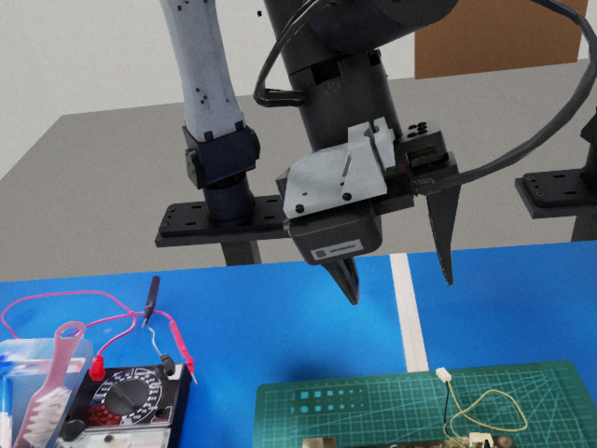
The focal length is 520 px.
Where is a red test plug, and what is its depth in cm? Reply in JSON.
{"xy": [98, 367], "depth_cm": 50.5}
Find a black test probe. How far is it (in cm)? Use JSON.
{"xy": [149, 301], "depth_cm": 61.5}
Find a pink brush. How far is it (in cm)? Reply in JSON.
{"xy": [52, 405], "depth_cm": 48.3}
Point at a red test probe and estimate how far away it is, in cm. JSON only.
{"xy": [182, 345], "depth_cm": 55.9}
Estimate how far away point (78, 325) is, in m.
0.56
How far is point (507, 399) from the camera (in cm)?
46.7
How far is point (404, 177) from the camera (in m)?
0.26
